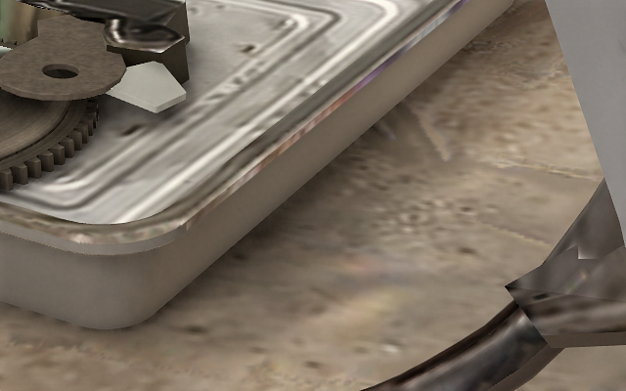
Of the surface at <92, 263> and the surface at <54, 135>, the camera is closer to the surface at <92, 263>.
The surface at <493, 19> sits 65 centimeters from the camera.
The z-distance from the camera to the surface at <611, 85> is 10 centimeters.
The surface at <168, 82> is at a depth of 57 centimeters.
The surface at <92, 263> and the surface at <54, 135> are 12 centimeters apart.
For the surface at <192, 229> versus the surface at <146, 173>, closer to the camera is the surface at <192, 229>.
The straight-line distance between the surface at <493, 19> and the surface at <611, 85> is 56 centimeters.
